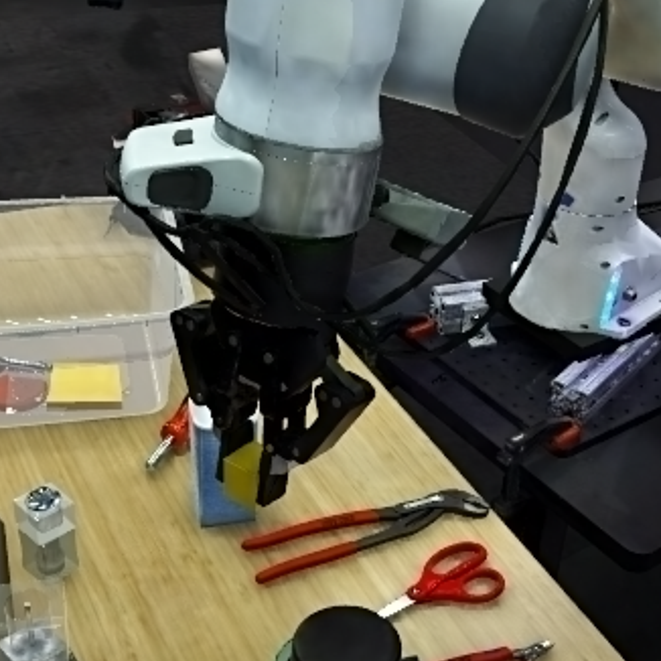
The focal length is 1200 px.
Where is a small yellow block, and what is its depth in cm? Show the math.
Pixel: (246, 483)
Opposite edges: (241, 504), (243, 446)
Size in the image = sqrt((243 - 241)^2 + (504 - 446)^2) = 58 px
Real size: about 3.5 cm
Distance = focal length * real size / size in the image = 1200 * 3.5 / 58 = 72.4 cm
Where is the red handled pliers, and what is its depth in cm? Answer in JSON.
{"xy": [404, 513], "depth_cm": 114.6}
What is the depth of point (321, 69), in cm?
56.6
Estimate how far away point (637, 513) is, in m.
1.225
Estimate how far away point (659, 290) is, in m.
1.433
